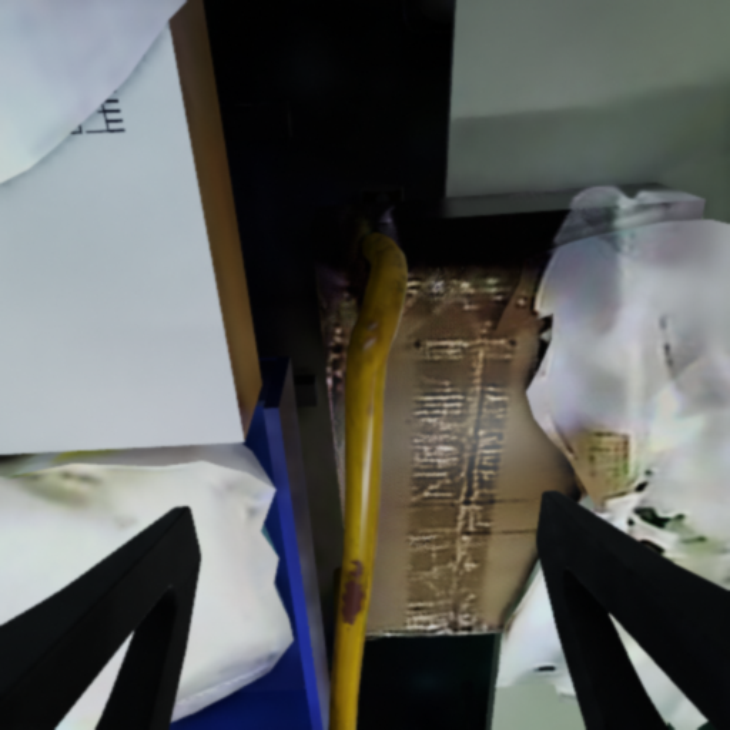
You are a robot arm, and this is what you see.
Operator: Could you estimate how far the surface at (509,666) is from the camera? Report lengths in metres.
Robot: 0.641 m
Operator: Which one is deeper in the image, the surface at (37,546) or the surface at (523,598)?
Robot: the surface at (523,598)
Operator: Report the depth value at the surface at (421,565). Report lengths in metres.
Robot: 0.596 m
Operator: Tell me which of the surface at (196,130) and the surface at (113,592) sits nearer to the lens.
Robot: the surface at (113,592)
Operator: depth of the surface at (561,275)
Report lengths in metres.
Robot: 0.439 m
